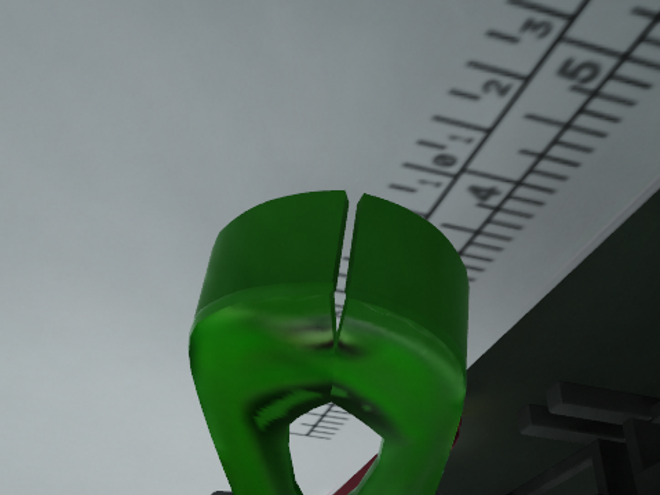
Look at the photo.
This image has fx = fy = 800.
| sensor-to-point at (631, 412) distance | 189 centimeters |
| the point at (385, 341) depth | 4 centimeters |
| the point at (644, 419) depth value | 191 centimeters |
| farther from camera (the point at (623, 404) vs the point at (266, 452)) | The point at (623, 404) |
| estimated depth of the point at (400, 477) | 6 centimeters |
| the point at (644, 419) to the point at (400, 477) straight line | 202 centimeters |
